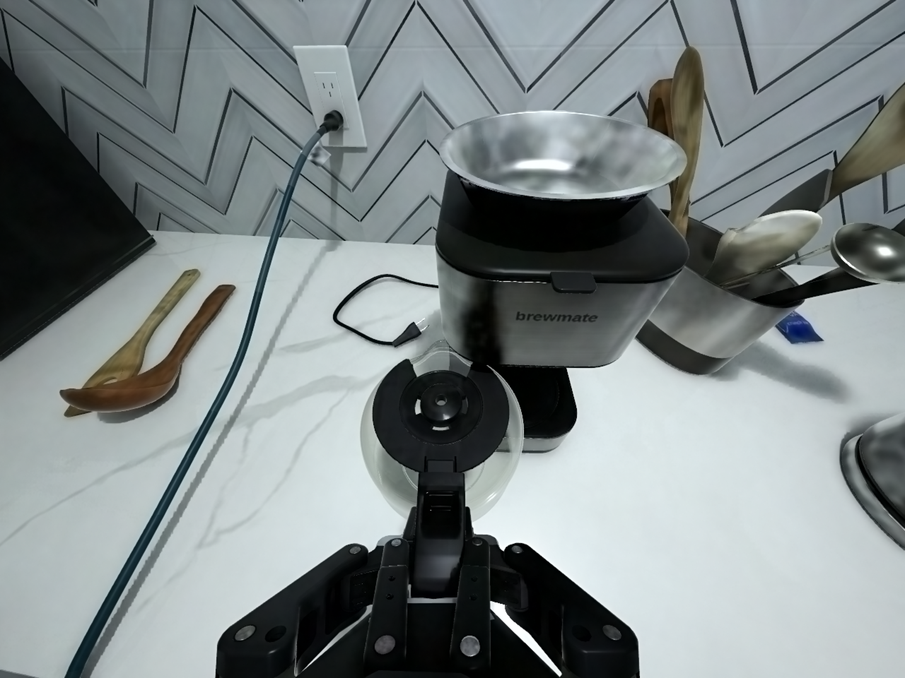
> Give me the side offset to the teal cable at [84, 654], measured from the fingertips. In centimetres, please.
27 centimetres left
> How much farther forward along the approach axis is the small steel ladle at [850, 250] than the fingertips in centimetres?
About 5 centimetres
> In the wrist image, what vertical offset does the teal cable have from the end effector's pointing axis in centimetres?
12 centimetres down
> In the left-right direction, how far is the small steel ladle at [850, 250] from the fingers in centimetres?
34 centimetres right
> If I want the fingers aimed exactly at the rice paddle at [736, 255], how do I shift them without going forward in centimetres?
31 centimetres right, 22 centimetres up
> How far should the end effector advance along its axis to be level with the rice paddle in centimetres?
About 11 centimetres
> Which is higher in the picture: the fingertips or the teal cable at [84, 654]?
The fingertips
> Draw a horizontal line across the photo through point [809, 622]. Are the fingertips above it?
Yes
